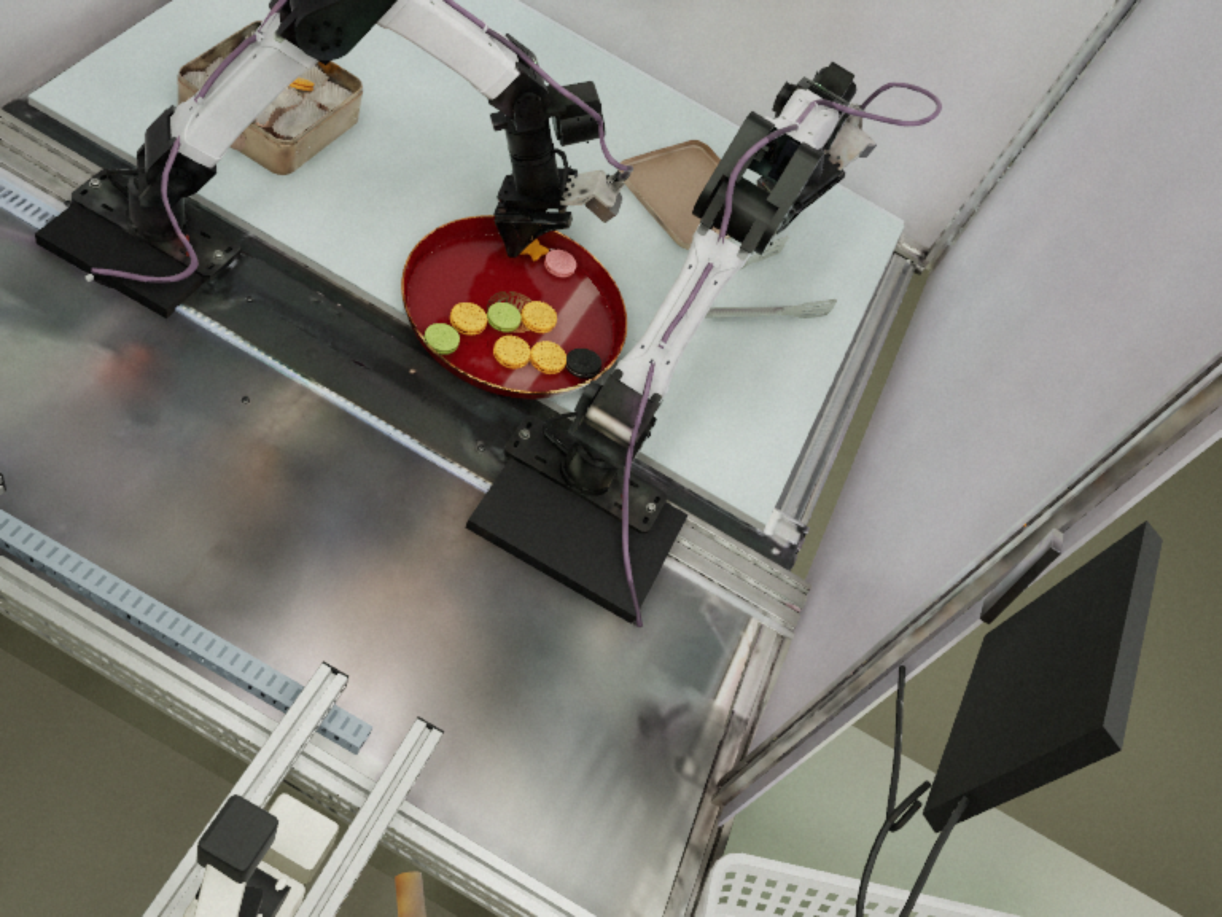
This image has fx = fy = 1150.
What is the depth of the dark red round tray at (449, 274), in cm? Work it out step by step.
Physical size ≈ 30.5 cm
Edge pixels: (401, 282), (626, 337)
Apparent size = sqrt((626 - 401)^2 + (337 - 282)^2) = 232 px
Distance from the camera = focal length * physical size / apparent size = 1150 * 30.5 / 232 = 151.2 cm
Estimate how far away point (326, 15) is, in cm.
117.5
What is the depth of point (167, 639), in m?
1.133
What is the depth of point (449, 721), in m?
1.194
